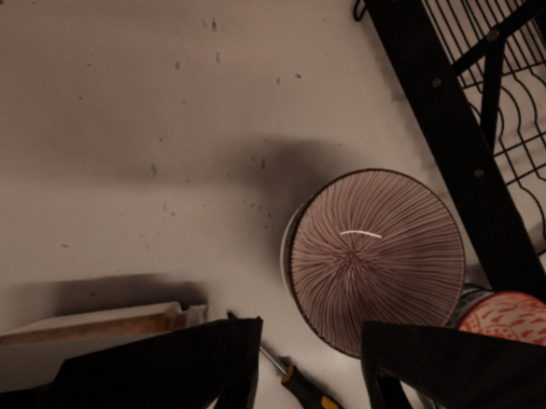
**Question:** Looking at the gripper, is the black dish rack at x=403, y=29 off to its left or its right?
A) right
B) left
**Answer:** A

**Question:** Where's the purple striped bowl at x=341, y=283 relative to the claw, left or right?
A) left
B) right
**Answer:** B

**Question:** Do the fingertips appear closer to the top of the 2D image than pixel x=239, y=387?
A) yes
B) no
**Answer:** A

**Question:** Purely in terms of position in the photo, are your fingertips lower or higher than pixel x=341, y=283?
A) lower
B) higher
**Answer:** A

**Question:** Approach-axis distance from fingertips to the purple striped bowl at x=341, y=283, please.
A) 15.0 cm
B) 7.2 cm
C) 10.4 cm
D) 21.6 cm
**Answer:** C

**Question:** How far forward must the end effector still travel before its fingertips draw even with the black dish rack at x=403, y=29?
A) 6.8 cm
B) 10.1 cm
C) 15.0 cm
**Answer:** C

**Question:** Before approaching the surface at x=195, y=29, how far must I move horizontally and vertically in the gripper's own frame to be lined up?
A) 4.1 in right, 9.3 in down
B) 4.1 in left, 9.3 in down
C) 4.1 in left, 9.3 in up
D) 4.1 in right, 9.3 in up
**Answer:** C

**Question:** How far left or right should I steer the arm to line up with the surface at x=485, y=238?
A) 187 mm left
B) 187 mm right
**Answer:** B

